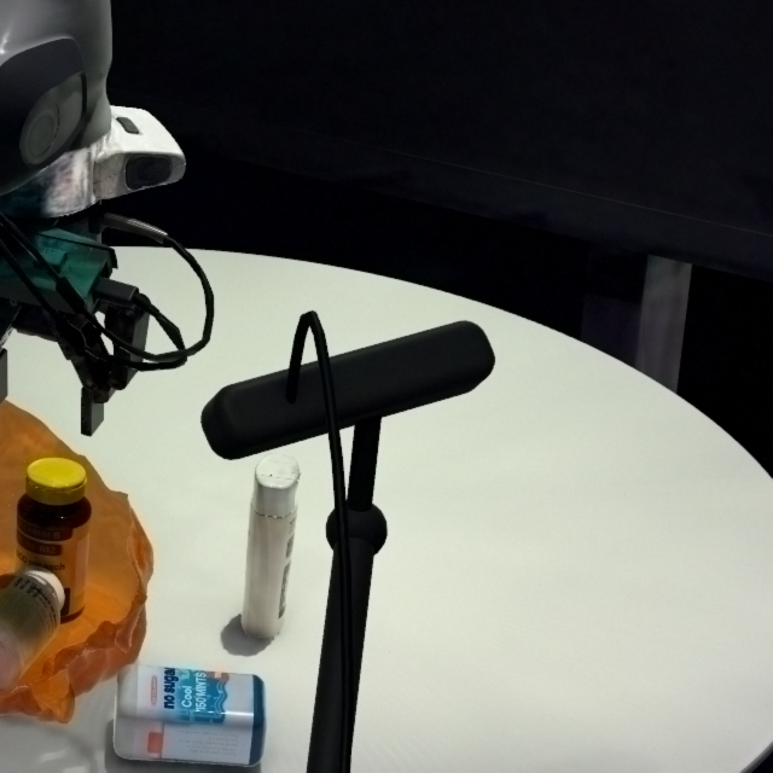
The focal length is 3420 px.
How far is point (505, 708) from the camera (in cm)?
225.8
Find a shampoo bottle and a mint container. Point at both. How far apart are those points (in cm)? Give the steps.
Shampoo bottle: pixel (271, 574), depth ~ 229.0 cm
Mint container: pixel (238, 731), depth ~ 215.7 cm
Offset in the image plane ~ 9.5 cm
Depth offset = 229.0 - 215.7 = 13.3 cm
Distance = sqrt(offset in the image plane**2 + depth offset**2) = sqrt(9.5**2 + 13.3**2) = 16.3 cm
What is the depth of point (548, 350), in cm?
272.6
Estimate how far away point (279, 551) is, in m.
2.283
